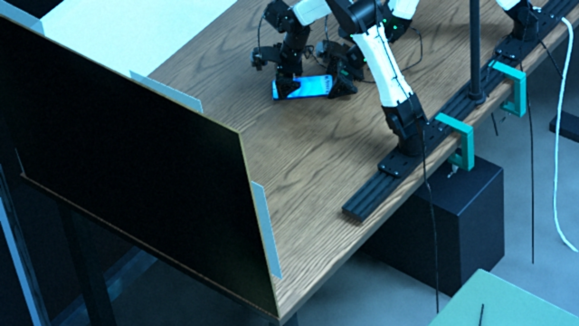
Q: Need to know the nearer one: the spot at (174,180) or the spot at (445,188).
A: The spot at (174,180)
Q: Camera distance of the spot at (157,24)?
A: 4.30 m
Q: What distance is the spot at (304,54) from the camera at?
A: 4.16 m
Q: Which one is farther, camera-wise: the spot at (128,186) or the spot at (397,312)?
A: The spot at (397,312)
